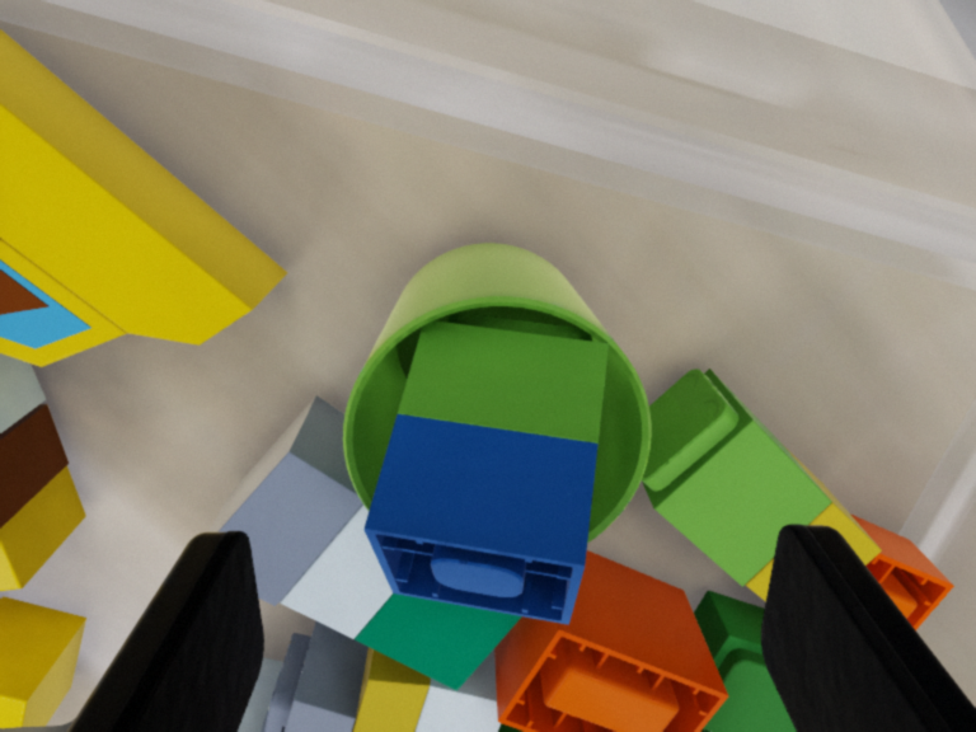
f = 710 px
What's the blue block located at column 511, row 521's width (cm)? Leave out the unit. 3.2
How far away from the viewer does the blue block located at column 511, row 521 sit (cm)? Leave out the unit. 10.2
